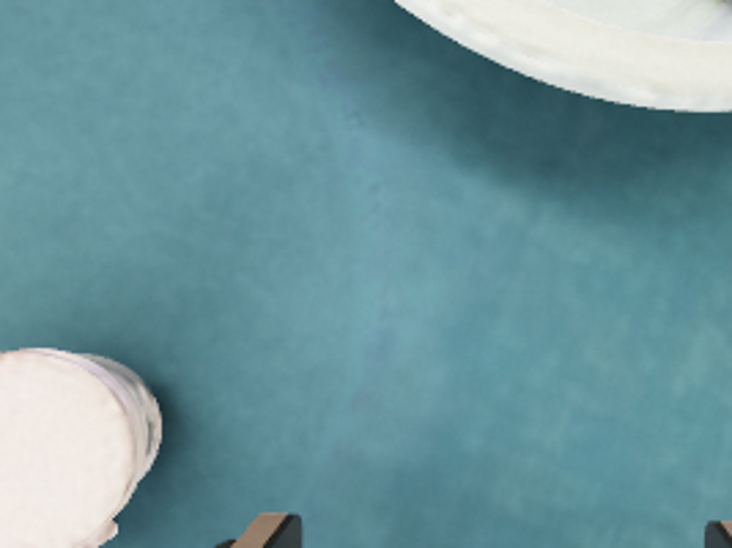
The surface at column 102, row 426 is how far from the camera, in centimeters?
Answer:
21.4 cm
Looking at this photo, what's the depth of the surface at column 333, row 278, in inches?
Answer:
10.4 in
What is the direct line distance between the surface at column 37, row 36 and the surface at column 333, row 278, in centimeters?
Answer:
11.9 cm
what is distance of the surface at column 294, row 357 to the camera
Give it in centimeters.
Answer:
26.2 cm
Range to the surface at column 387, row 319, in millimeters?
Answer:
263 mm
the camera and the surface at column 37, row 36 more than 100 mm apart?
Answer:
Yes
